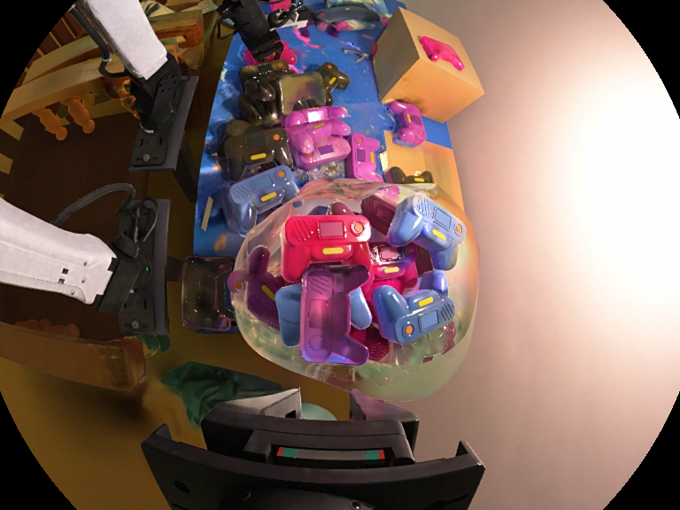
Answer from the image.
By my estimate, the pink toy at (307, 238) is 284 millimetres from the camera.
The photo places the blue toy at (416, 315) at a depth of 301 millimetres.
The surface at (287, 76) lies at roughly 352 millimetres from the camera.
The distance between the lens and the cardboard box at (405, 57) is 422 millimetres.
The distance from the camera to the surface at (332, 112) is 416 millimetres.
The surface at (403, 96) has a depth from the camera of 517 millimetres.
When the surface at (360, 282) and the surface at (340, 141) are compared by camera distance, the farther is the surface at (340, 141).
For the surface at (205, 303) versus the surface at (431, 81), closer to the camera is the surface at (205, 303).
